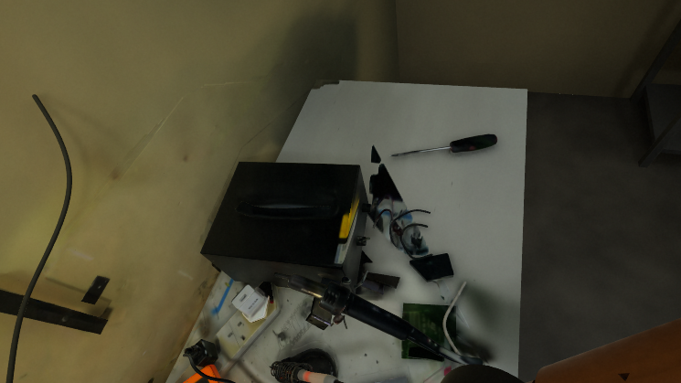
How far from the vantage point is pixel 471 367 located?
29.0 centimetres

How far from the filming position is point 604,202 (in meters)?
1.425

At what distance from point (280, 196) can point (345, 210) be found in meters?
0.126

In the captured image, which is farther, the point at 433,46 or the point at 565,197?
the point at 433,46

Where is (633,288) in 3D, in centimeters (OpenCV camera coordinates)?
(104.7, 34.7, 122.9)

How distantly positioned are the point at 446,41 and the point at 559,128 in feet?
2.302

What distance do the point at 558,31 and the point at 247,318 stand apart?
1.758m

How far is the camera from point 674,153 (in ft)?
4.569

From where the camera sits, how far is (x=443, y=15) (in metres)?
1.651

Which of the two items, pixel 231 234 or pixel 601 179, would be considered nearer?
pixel 231 234

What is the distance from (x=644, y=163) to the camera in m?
1.459

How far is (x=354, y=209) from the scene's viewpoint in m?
0.587

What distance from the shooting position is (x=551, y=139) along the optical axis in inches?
64.82

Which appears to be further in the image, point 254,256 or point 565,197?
point 565,197

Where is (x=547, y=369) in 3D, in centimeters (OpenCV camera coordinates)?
(11.8, 10.2, 19.6)

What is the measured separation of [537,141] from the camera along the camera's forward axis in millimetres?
1656

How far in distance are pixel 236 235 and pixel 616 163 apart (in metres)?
1.685
